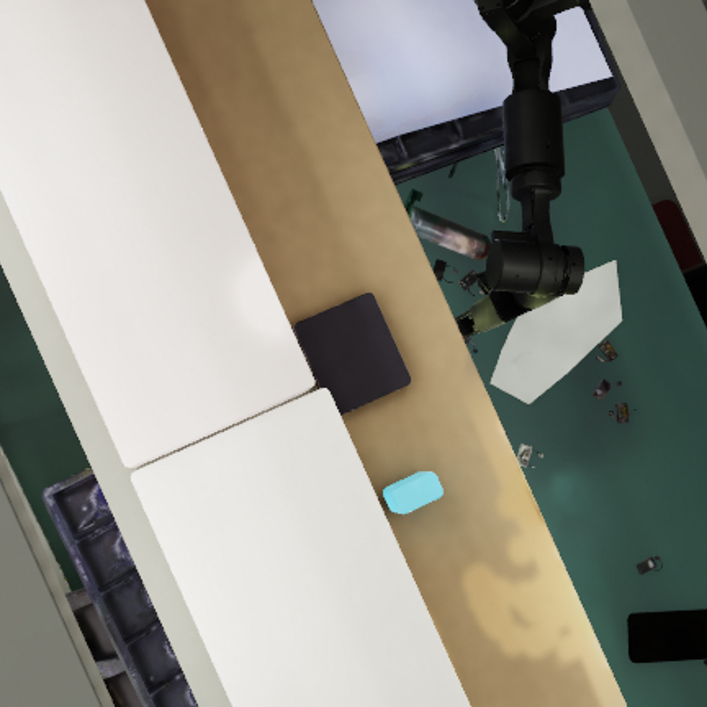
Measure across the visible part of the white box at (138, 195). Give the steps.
True span ≈ 18.9 cm
Edge pixels: (26, 246), (215, 161)
Span in the image = √((215 - 26)² + (246 - 161)²) = 207 px
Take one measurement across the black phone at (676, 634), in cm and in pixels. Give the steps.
True span ≈ 7.5 cm
Edge pixels: (676, 610), (678, 660)
Span in the image = √((678 - 676)² + (660 - 610)²) = 50 px
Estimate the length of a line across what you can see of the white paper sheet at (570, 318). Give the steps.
True span ≈ 25.7 cm
Edge pixels: (497, 386), (616, 276)
Span in the image = √((616 - 497)² + (386 - 276)²) = 162 px
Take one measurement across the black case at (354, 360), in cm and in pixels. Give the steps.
True span ≈ 10.2 cm
Edge pixels: (331, 307), (372, 400)
Span in the image = √((372 - 331)² + (400 - 307)²) = 102 px
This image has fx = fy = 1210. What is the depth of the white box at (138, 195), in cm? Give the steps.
Depth = focal length · true span / span in the image = 1210 · 18.9 / 207 = 110.5 cm
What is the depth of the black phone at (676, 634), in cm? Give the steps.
Depth = focal length · true span / span in the image = 1210 · 7.5 / 50 = 181.5 cm
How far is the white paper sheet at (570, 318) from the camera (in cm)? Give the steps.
Depth = focal length · true span / span in the image = 1210 · 25.7 / 162 = 192.0 cm
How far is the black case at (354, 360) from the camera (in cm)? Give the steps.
Depth = focal length · true span / span in the image = 1210 · 10.2 / 102 = 121.0 cm
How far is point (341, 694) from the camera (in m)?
1.129
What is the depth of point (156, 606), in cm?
116.5
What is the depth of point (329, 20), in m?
1.599
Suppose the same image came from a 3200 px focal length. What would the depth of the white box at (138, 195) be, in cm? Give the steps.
Depth = focal length · true span / span in the image = 3200 · 18.9 / 207 = 292.2 cm
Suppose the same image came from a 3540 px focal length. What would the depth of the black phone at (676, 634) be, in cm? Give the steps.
Depth = focal length · true span / span in the image = 3540 · 7.5 / 50 = 531.0 cm
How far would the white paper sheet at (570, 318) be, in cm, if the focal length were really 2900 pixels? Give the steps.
Depth = focal length · true span / span in the image = 2900 · 25.7 / 162 = 460.1 cm
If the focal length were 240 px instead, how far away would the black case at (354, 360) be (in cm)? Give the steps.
Depth = focal length · true span / span in the image = 240 · 10.2 / 102 = 24.0 cm
